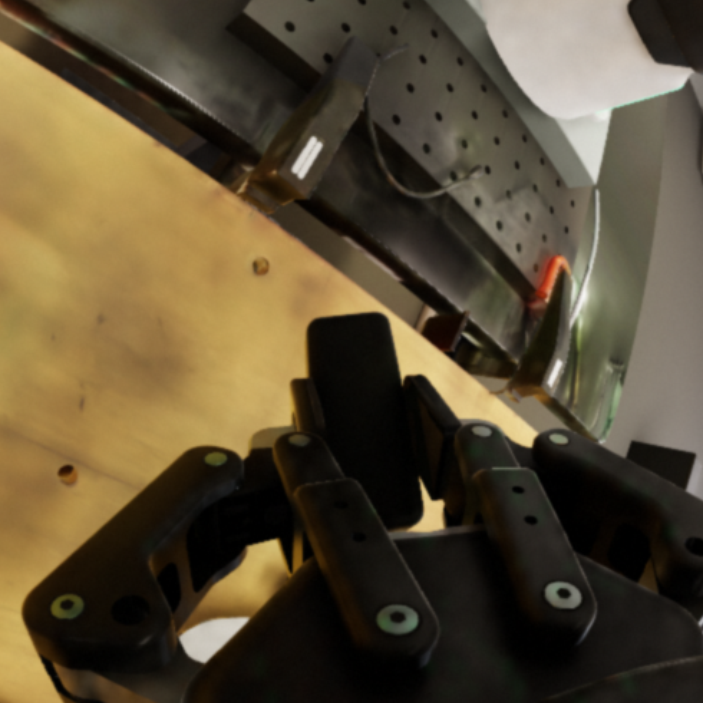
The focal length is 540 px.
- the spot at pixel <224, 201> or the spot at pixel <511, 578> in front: the spot at pixel <511, 578>
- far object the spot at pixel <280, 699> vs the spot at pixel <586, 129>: the spot at pixel <586, 129>
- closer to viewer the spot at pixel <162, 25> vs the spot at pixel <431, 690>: the spot at pixel <431, 690>
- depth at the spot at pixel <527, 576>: 7.4 cm
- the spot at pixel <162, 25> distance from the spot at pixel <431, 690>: 26.0 cm
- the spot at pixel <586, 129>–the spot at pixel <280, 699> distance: 40.2 cm
